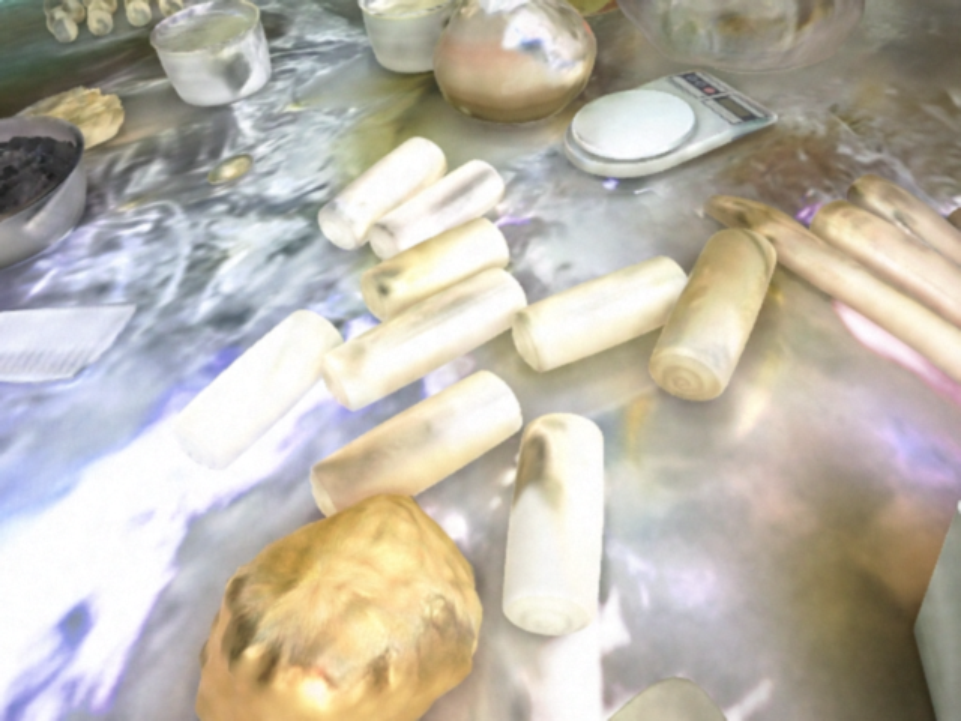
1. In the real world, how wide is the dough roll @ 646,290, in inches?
2.5 inches
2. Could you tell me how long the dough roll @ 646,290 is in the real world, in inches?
6.5 inches
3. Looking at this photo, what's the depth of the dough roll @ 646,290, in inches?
32.7 inches
